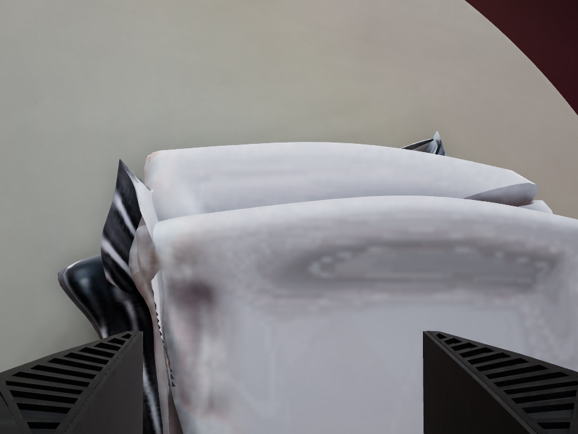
Next target pixel (215, 73): what gripper-frame move gets the fingertips there?
Left 3.1 centimetres / up 11.9 centimetres / forward 19.4 centimetres

How far does the arm still need to advance before the fingertips are even with pixel (24, 296)?
16.2 centimetres

How far apart sideways are the gripper tips and pixel (24, 296), and in what direction?
Left 13.5 centimetres

